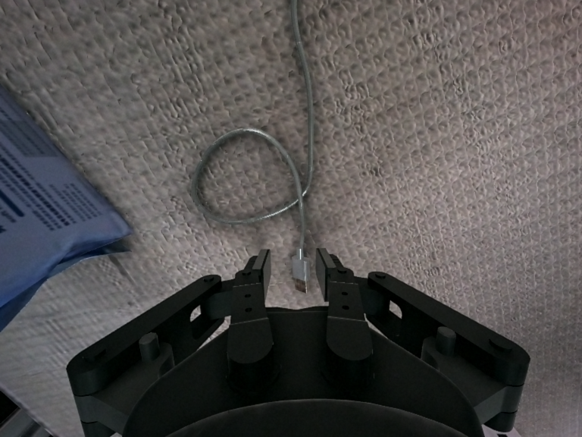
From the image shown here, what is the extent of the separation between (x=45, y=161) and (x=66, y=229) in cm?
4.9

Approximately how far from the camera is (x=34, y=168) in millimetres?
124

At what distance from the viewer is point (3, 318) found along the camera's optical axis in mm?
96

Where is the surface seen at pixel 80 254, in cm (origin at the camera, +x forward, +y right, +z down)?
(13.4, -13.8, 2.4)

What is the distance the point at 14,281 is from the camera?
95 millimetres

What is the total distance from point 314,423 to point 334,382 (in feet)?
0.121

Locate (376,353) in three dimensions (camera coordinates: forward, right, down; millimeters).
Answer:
(61, 25, 40)

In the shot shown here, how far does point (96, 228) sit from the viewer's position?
0.139 m

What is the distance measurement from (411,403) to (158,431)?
56mm

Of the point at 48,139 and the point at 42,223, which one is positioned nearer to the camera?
the point at 42,223

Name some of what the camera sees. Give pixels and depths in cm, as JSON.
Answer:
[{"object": "cable", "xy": [193, 189], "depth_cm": 15.0}]

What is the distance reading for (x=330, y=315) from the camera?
69mm

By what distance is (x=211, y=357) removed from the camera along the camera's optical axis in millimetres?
60

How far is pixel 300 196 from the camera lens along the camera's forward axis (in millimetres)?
149

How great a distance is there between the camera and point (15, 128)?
12.6 cm

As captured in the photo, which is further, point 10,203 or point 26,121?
point 26,121

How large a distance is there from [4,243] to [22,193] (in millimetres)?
33

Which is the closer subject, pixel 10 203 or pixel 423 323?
pixel 423 323
